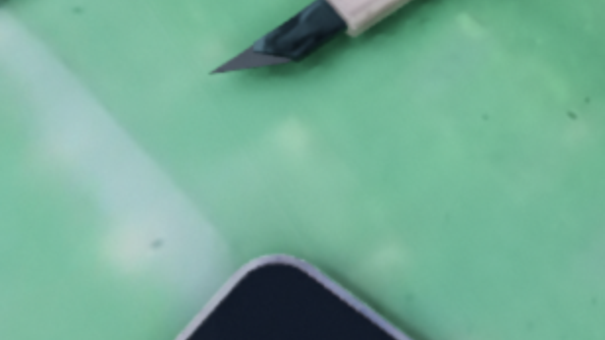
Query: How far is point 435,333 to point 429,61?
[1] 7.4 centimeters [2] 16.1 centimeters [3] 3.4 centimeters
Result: 1
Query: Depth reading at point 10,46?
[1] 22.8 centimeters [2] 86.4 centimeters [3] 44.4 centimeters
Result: 3
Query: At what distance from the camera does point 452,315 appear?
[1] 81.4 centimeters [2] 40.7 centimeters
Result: 2
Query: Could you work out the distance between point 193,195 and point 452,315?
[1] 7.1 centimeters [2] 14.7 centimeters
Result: 1
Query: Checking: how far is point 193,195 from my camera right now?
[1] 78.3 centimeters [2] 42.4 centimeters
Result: 2
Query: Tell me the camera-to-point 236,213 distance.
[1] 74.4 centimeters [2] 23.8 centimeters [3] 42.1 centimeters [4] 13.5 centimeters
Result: 3
